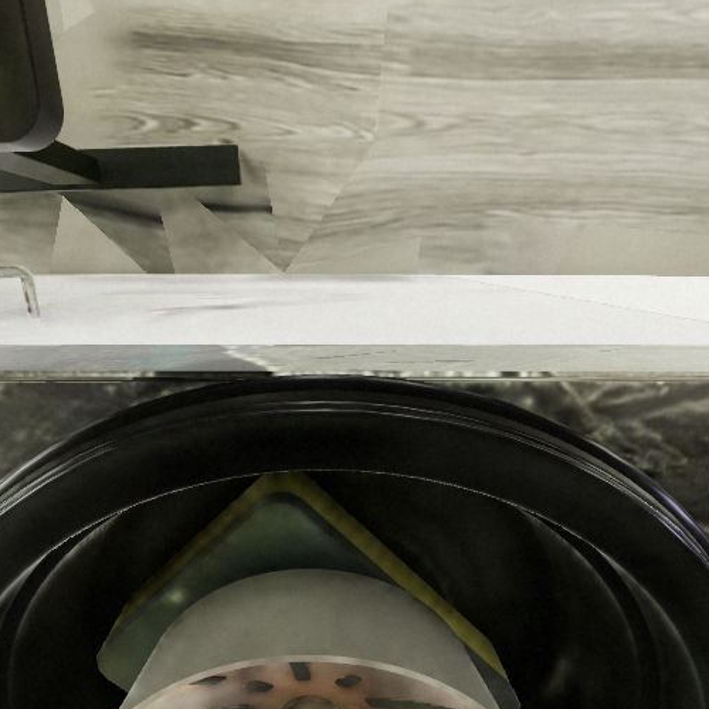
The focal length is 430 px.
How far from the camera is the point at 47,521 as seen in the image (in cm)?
6.0

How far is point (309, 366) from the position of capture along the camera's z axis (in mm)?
116

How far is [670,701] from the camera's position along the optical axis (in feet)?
0.30

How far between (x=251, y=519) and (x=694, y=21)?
48.02 inches

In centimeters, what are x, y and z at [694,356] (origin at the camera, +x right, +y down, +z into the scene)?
(9.7, 0.3, 13.9)

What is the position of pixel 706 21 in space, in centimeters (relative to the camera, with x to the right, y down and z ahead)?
(62.4, -58.9, 93.1)

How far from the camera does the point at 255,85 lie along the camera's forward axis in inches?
33.98

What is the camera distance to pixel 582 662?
113 millimetres

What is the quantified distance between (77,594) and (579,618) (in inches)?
5.24

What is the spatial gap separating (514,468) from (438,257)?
0.94 meters

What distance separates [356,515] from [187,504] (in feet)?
0.15

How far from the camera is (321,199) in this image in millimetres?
917

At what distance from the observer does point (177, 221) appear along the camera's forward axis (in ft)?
2.93

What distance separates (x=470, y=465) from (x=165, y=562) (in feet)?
0.31

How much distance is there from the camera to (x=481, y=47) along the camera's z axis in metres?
0.90

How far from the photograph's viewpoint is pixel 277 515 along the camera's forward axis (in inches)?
3.51

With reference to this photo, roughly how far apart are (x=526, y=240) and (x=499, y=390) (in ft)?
3.12

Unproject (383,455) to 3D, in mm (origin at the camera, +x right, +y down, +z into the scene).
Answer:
(4, 16, 63)
